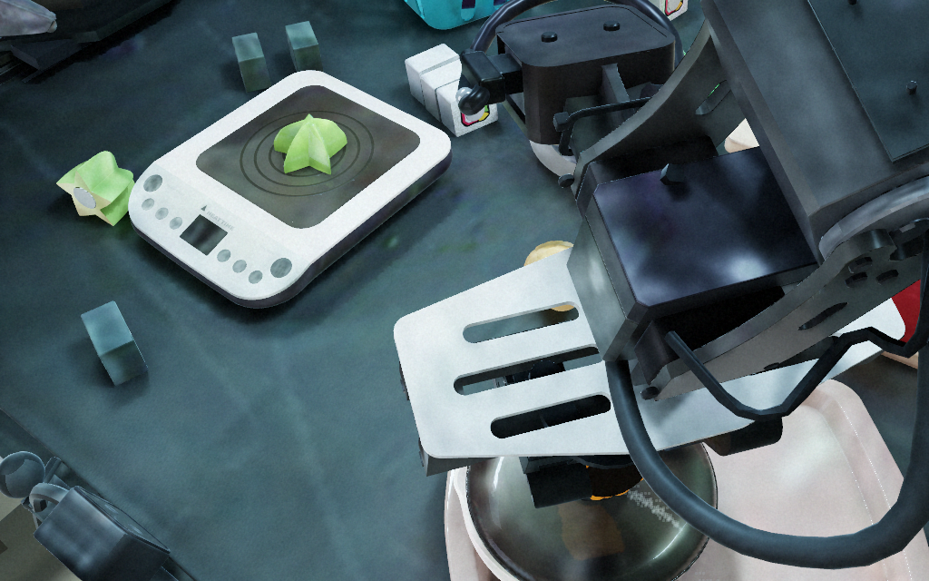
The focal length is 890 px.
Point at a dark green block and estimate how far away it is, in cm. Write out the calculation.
Pixel: (115, 339)
Edges: (96, 307), (131, 378)
Span in pixels = √((131 − 96)² + (378 − 307)²) = 79 px
Actual span ≈ 4.6 cm
Depth = focal length × actual span ÷ span in pixels = 890 × 4.6 ÷ 79 = 51.8 cm
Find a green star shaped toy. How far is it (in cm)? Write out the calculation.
Pixel: (303, 134)
Edges: (274, 143), (345, 144)
Span in pixels = √((345 − 274)² + (144 − 143)²) = 71 px
Actual span ≈ 4.7 cm
Depth = focal length × actual span ÷ span in pixels = 890 × 4.7 ÷ 71 = 58.9 cm
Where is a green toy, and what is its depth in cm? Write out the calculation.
Pixel: (92, 191)
Edges: (77, 165), (125, 213)
Span in pixels = √((125 − 77)² + (213 − 165)²) = 68 px
Actual span ≈ 4.5 cm
Depth = focal length × actual span ÷ span in pixels = 890 × 4.5 ÷ 68 = 58.9 cm
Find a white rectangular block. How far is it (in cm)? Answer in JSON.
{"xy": [436, 81], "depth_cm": 64.4}
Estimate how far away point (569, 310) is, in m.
0.537
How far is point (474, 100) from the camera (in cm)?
26.1
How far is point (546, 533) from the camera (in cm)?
39.1
